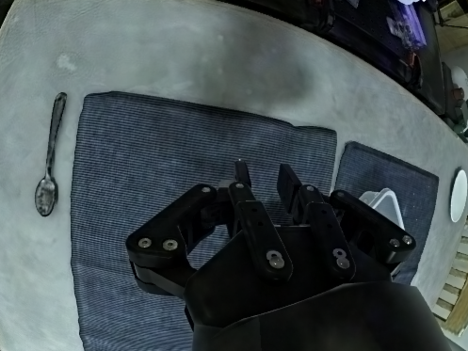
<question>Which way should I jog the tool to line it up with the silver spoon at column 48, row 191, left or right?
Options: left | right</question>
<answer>left</answer>
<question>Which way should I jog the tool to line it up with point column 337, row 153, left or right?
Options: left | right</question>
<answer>right</answer>
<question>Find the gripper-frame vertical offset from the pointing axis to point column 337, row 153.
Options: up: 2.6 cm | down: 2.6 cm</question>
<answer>down: 2.6 cm</answer>
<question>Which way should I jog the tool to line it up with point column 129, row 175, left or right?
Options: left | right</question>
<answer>left</answer>
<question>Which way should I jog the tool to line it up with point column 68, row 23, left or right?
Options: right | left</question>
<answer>left</answer>
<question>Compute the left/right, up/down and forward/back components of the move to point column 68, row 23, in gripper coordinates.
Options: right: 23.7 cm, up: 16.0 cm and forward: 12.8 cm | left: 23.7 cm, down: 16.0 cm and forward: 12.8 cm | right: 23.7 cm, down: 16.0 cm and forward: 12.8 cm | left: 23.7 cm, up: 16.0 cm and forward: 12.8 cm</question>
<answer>left: 23.7 cm, up: 16.0 cm and forward: 12.8 cm</answer>
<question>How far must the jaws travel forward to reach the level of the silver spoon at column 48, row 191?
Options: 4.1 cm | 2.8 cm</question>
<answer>4.1 cm</answer>
